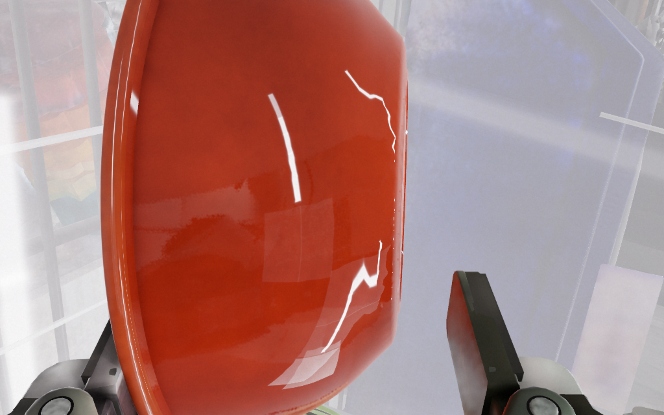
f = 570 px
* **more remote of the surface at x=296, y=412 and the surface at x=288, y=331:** surface at x=296, y=412
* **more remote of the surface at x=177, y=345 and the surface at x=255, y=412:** surface at x=255, y=412
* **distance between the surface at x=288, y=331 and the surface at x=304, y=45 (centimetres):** 6.0
